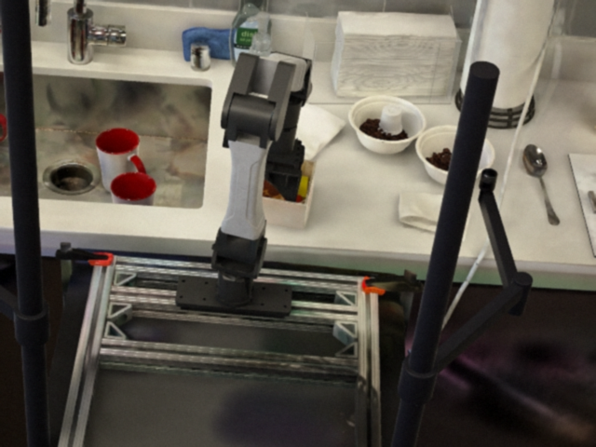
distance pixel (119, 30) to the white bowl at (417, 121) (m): 0.64
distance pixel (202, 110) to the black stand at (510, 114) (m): 0.65
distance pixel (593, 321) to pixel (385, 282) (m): 0.48
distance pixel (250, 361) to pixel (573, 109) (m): 1.01
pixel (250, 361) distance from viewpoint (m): 2.31
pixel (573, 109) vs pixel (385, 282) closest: pixel (385, 282)
